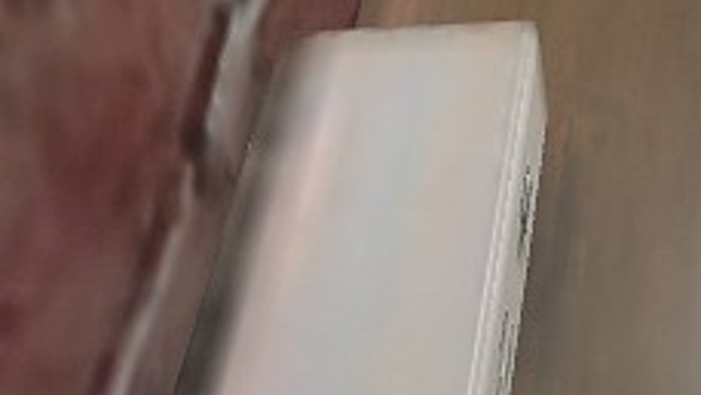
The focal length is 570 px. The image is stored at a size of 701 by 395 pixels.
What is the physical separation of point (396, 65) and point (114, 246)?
80 millimetres

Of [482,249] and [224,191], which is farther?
[224,191]

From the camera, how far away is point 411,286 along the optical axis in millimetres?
121

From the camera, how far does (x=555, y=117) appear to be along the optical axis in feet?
0.575

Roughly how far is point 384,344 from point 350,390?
12 millimetres

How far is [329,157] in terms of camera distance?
14.1cm

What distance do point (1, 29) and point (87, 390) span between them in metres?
0.070

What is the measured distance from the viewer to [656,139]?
0.534 ft

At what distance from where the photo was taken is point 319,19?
202 mm

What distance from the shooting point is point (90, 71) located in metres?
0.113

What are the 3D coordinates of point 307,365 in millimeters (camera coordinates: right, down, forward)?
(-10, 37, 122)

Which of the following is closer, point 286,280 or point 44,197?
point 44,197

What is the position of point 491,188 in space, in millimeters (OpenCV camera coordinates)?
(30, -2, 123)

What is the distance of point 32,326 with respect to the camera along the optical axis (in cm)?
10.0

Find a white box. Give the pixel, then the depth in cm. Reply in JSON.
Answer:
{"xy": [408, 316], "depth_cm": 11.8}

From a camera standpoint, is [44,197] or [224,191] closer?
[44,197]

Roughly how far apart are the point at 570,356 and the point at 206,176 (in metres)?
0.107

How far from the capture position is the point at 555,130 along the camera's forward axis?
17.4 centimetres
